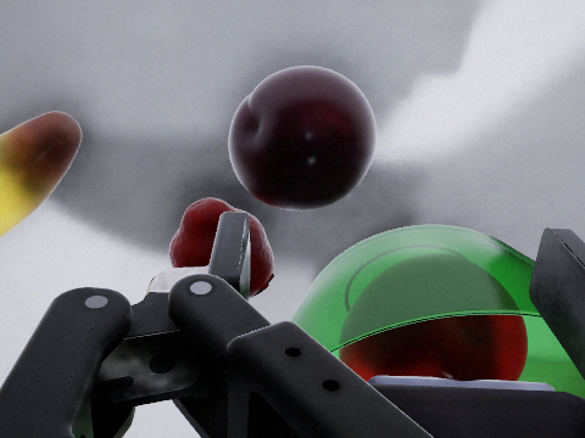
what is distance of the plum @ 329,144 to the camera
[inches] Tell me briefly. I'd say 8.1 inches.
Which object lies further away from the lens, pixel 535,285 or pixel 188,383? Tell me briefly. Pixel 535,285 is deeper.
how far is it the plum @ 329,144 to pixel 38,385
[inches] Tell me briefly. That's roughly 5.3 inches.
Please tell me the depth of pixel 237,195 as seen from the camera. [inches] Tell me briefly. 10.9 inches, roughly.
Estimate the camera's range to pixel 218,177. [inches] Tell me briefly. Pixel 218,177 sits about 10.6 inches away.
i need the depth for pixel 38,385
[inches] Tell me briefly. The depth is 3.6 inches.
